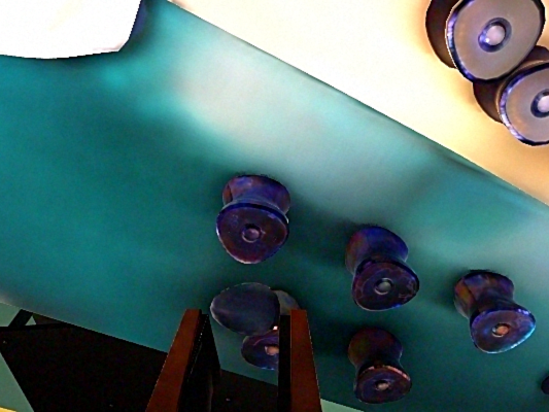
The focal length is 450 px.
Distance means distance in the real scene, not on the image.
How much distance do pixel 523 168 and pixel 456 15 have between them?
2.61 inches

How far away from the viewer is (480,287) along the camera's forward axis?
168mm

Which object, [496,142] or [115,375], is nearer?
[496,142]

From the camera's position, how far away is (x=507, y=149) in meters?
0.144

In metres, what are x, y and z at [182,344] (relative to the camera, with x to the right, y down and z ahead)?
(-0.023, 0.035, 0.114)

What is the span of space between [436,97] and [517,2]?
3.6cm

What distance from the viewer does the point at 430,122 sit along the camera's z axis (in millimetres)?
140

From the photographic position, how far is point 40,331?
26.40 inches

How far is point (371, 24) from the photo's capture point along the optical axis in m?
0.127

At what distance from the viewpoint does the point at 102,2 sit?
0.119m

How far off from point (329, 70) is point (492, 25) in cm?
4.5

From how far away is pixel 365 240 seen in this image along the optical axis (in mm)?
160

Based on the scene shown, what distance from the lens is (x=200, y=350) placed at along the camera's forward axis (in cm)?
11.2

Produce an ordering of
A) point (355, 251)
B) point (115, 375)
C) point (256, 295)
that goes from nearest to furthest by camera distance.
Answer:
point (256, 295), point (355, 251), point (115, 375)

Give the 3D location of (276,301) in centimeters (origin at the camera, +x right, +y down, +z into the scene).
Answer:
(0.1, 2.7, 12.6)

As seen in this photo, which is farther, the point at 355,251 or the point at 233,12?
the point at 355,251

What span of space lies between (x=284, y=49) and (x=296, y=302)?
0.323 ft

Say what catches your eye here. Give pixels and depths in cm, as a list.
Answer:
- dark purple waisted spool (374, 244): 15.8 cm
